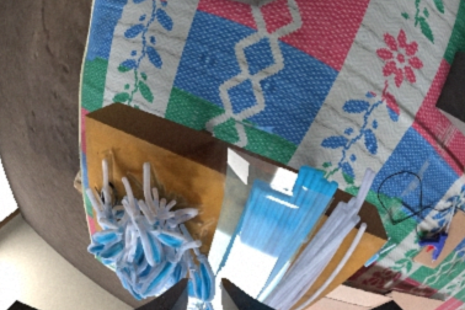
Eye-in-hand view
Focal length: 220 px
What direction, left or right, puts the gripper in line with the long white stick near 351,220?
right

whats the distance gripper tips -> point 116,226
Answer in centimeters. Just the number.
12.6

alignment move for point 255,49? Answer in centimeters. Just the number. Positive means right and up.
(+9.5, +25.9)

Could you work out how far sideways the hand needs to shift to line up with point 209,274? Answer in centimeters. Just the number. Use signs: + is right.
+0.7

vertical distance from gripper axis to the long white stick near 351,220 (tool frame)? Answer in centimeters. Just the number. Positive means up.
+2.4

What's the camera's distance to the long white stick near 351,220? Answer in centimeters. Just the number.
16.9

